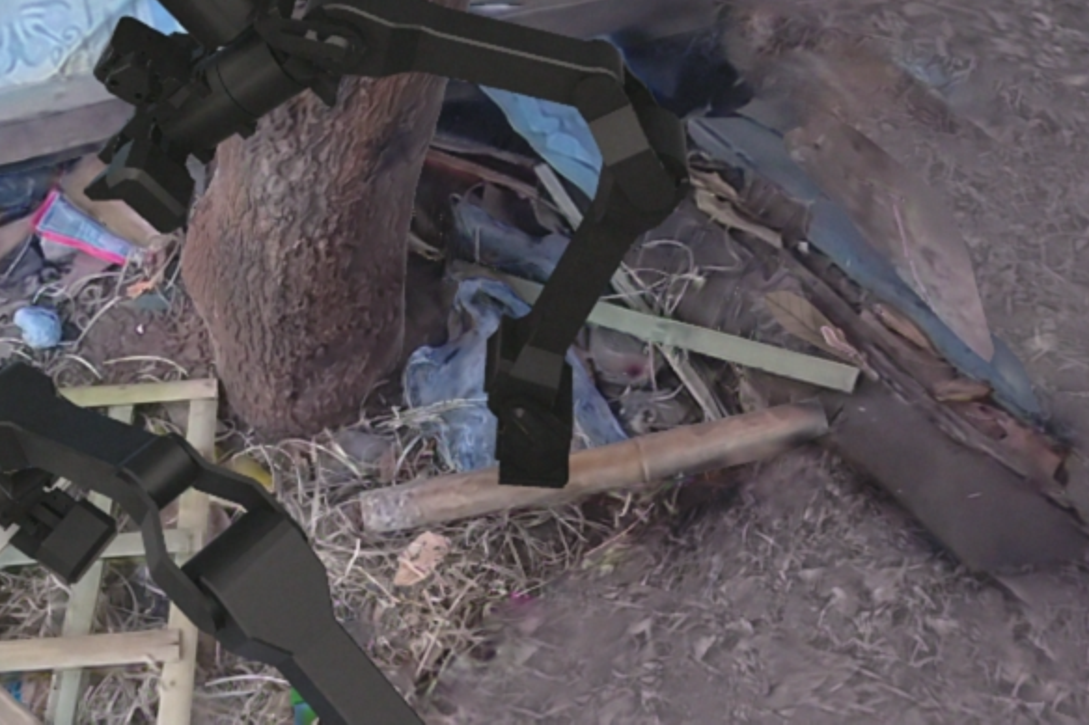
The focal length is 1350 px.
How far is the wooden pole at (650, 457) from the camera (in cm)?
131.0
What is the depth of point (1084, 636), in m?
1.15
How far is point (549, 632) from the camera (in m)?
1.25
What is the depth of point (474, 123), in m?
1.68
